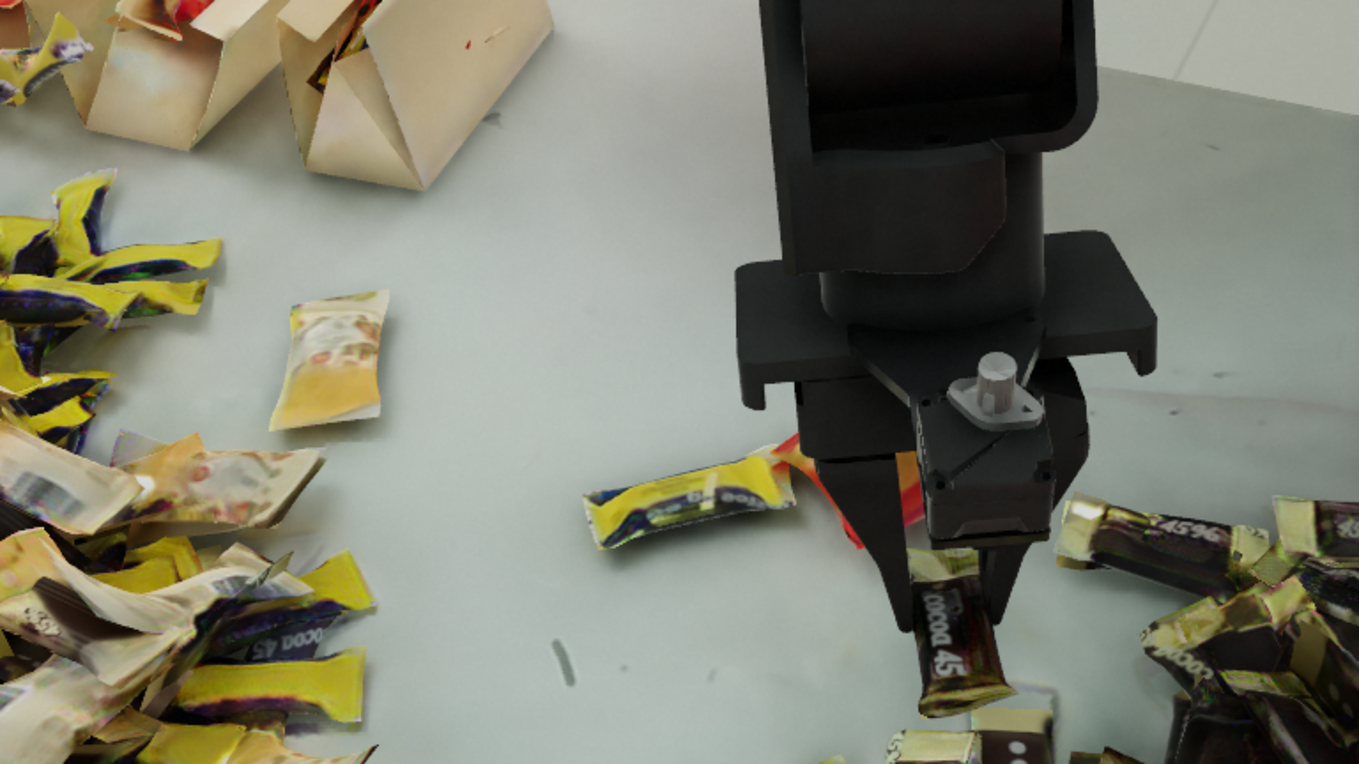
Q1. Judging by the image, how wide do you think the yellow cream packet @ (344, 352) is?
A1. About 34 mm.

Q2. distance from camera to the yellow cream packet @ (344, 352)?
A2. Around 608 mm.

